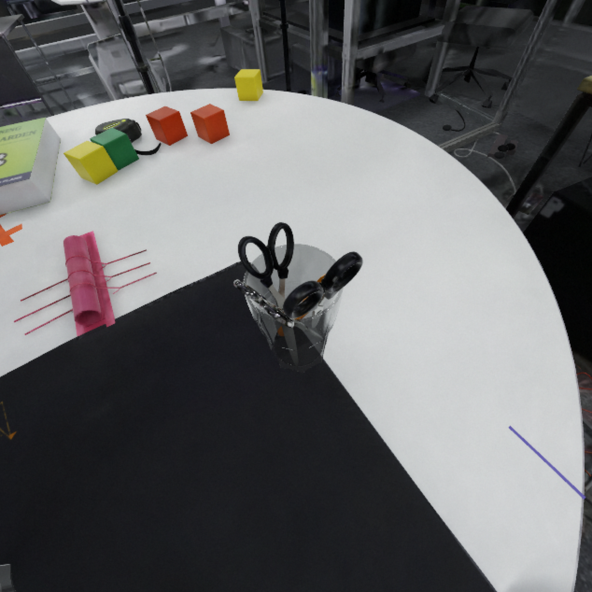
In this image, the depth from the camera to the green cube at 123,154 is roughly 55.8cm.
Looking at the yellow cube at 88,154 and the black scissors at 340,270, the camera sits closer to the black scissors.
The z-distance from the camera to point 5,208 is 50.2cm.
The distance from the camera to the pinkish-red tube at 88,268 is 38.9cm.
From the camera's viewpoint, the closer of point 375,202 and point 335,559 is point 335,559.
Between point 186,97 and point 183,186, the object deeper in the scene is point 186,97.
